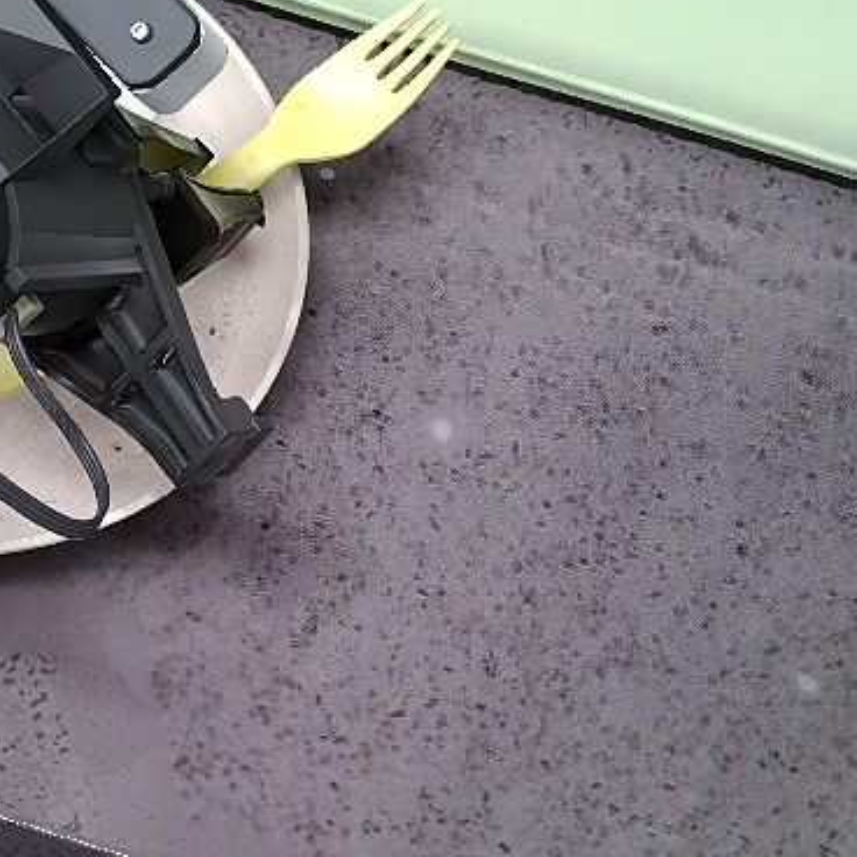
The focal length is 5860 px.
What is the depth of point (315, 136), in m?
1.546
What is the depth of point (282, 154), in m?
1.539
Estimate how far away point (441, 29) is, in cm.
154.5
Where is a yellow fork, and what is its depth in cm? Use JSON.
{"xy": [350, 119], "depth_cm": 154.9}
